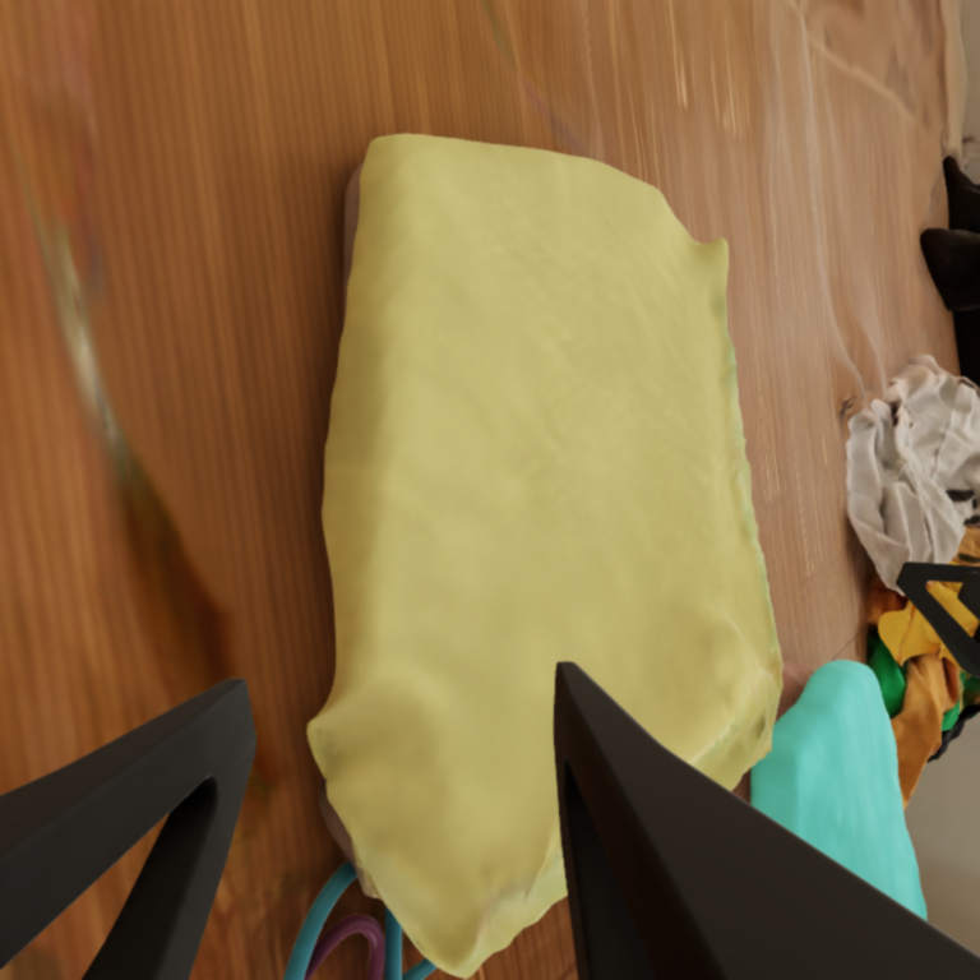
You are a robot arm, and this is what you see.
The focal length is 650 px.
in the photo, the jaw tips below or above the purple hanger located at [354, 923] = above
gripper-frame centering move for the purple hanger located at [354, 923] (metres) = left by 0.034, down by 0.157
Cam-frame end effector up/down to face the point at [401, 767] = down
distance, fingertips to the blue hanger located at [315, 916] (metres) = 0.158
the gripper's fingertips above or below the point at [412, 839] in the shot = above
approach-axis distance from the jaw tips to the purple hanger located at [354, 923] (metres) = 0.070
